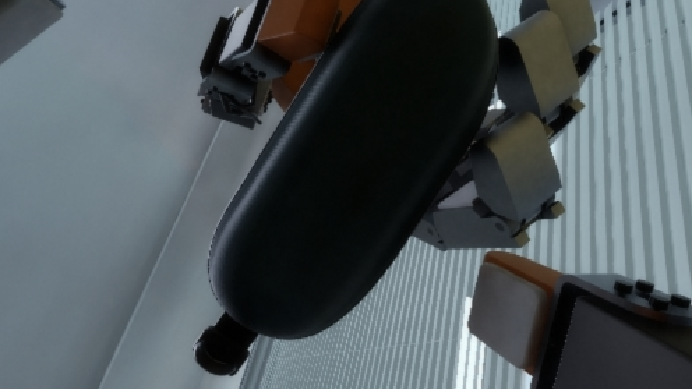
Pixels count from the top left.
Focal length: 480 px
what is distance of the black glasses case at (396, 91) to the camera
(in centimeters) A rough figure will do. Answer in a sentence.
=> From the viewpoint of this photo, the black glasses case at (396, 91) is 17 cm away.
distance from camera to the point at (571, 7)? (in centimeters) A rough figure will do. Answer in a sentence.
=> Along the camera's viewing axis, the point at (571, 7) is 22 cm out.
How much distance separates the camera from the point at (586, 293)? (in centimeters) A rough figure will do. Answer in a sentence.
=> As far as I can tell, the point at (586, 293) is 12 cm from the camera.
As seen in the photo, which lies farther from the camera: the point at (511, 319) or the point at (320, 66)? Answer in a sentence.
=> Between the point at (511, 319) and the point at (320, 66), the more distant from the lens is the point at (320, 66).
